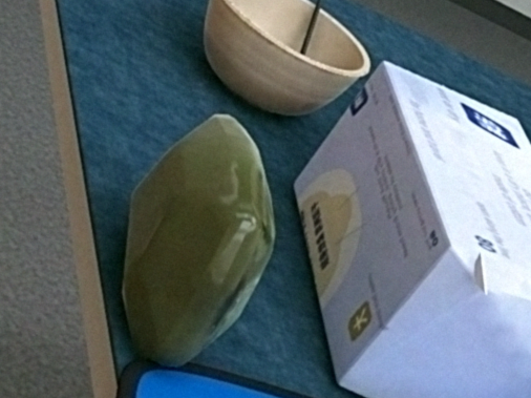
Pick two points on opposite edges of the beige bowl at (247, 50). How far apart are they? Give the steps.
Actual size ≈ 10.7 cm
Edges: (207, 8), (342, 92)
Size in the image = √((342 − 207)² + (92 − 8)²) = 159 px
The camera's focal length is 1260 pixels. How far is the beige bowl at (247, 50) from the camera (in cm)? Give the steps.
Distance = focal length × actual size / size in the image = 1260 × 10.7 / 159 = 84.8 cm
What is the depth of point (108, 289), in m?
0.600
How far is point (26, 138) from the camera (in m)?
2.230
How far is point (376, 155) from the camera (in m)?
0.696
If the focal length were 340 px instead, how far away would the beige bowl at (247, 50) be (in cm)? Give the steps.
Distance = focal length × actual size / size in the image = 340 × 10.7 / 159 = 22.9 cm
